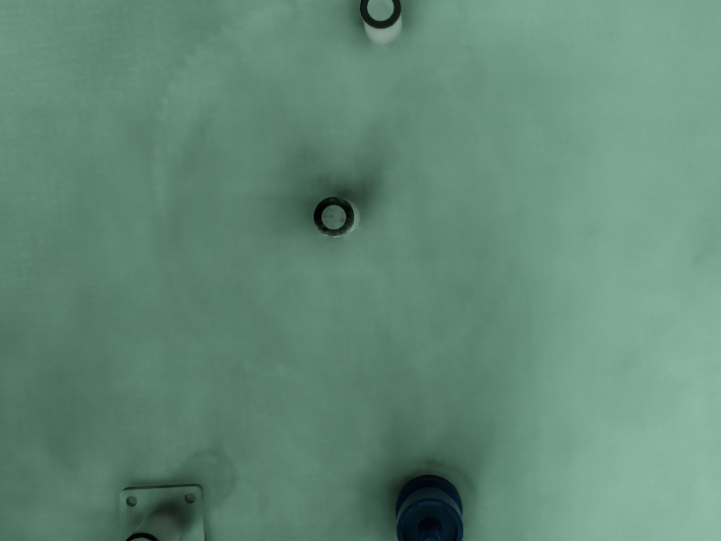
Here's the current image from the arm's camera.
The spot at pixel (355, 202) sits 19 cm from the camera.
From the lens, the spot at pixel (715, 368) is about 19 cm away.
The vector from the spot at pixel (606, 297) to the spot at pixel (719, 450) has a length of 4 cm.
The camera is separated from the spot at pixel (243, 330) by 19 cm.
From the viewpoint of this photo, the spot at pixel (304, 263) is 19 cm away.
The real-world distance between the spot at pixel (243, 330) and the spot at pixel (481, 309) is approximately 5 cm.
